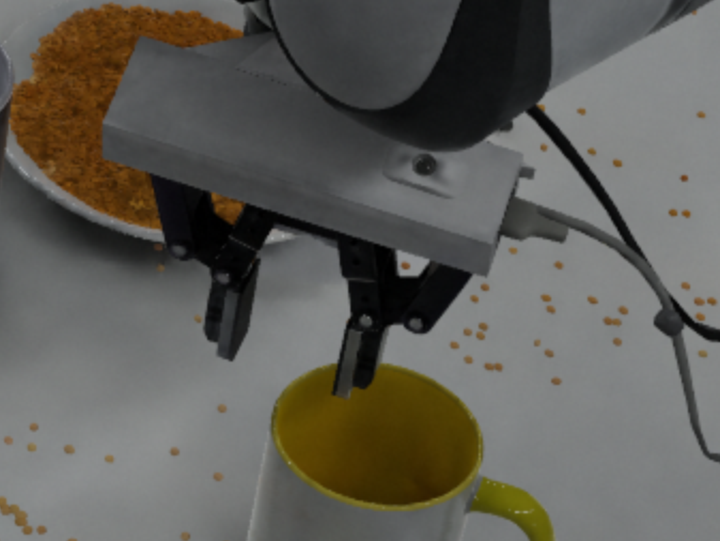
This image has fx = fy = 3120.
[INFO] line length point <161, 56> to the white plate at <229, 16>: 0.50 m.
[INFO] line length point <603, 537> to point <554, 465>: 0.04 m.
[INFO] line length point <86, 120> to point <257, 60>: 0.43 m.
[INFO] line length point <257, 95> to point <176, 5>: 0.51 m.
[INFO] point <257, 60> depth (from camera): 1.02 m.
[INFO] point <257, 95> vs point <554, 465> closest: Point <257, 95>.
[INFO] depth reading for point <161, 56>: 1.01 m.
